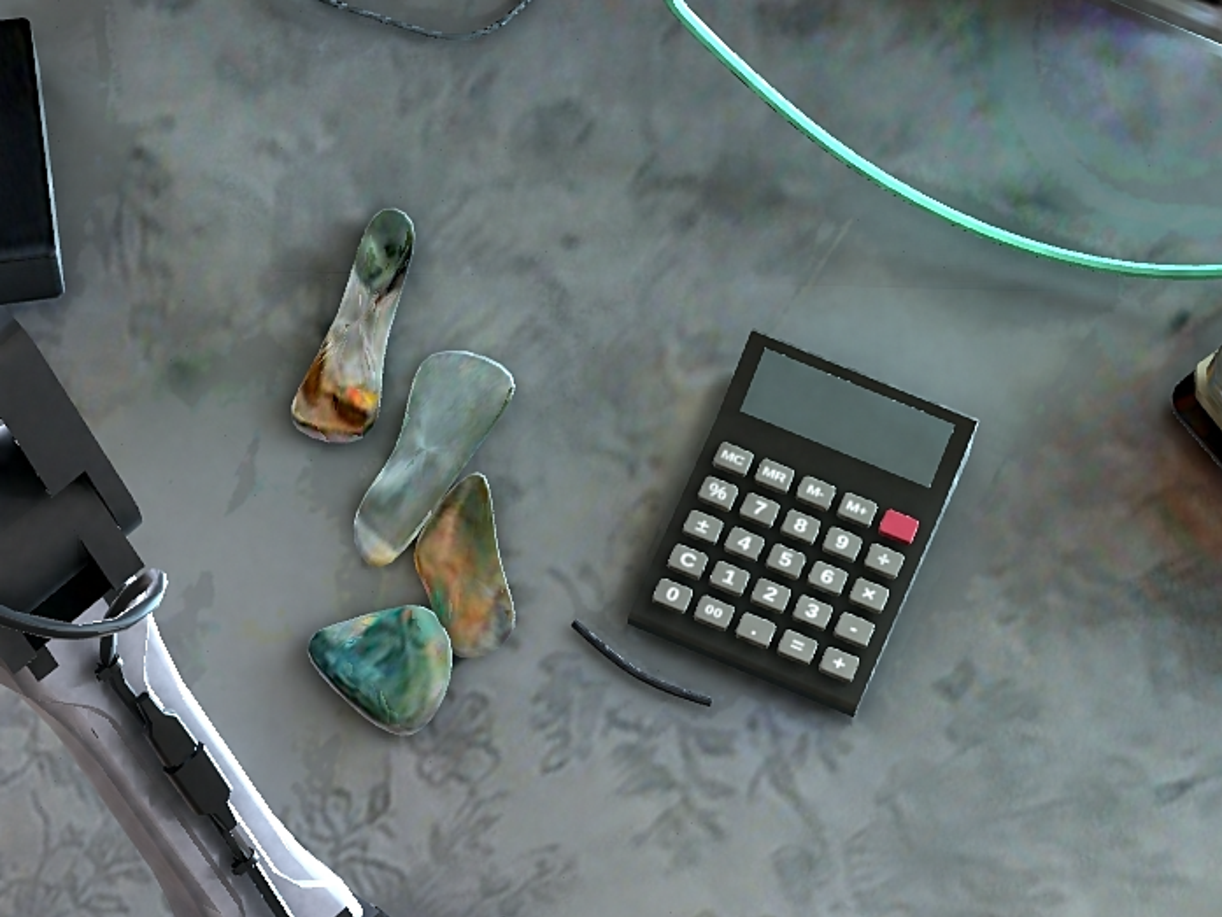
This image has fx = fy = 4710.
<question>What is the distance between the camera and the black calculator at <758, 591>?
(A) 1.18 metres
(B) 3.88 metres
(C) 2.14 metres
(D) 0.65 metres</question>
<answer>C</answer>
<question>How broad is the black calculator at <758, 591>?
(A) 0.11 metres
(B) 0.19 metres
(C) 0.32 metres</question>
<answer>A</answer>
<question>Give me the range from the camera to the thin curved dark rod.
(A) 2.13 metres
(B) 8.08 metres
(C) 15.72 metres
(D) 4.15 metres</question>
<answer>A</answer>
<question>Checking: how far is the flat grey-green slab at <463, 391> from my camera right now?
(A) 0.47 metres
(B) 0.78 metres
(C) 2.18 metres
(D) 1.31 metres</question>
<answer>C</answer>
